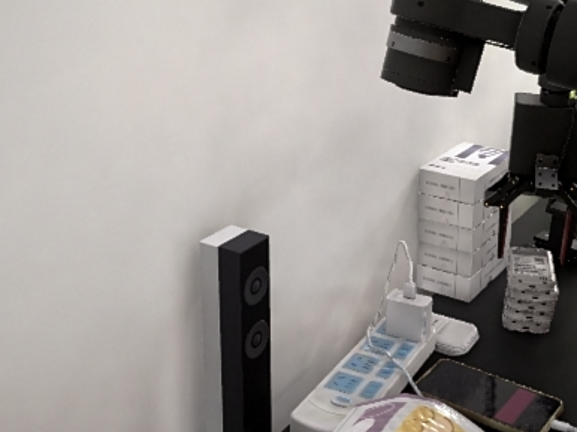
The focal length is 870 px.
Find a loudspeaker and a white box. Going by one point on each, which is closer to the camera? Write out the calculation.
Loudspeaker: at (239, 278), depth ~ 77.8 cm
White box: at (446, 216), depth ~ 121.2 cm
Compare the depths: 77.8 < 121.2
Closer: loudspeaker
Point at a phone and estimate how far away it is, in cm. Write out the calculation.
Location: (450, 381)
Edges: (423, 376), (551, 423)
Apparent size = sqrt((551 - 423)**2 + (423 - 376)**2) = 136 px
Real size ~ 16.1 cm
Distance from the camera = focal length * real size / apparent size = 870 * 16.1 / 136 = 103.0 cm
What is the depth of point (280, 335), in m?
0.97
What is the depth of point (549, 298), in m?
1.14
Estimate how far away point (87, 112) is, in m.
0.68
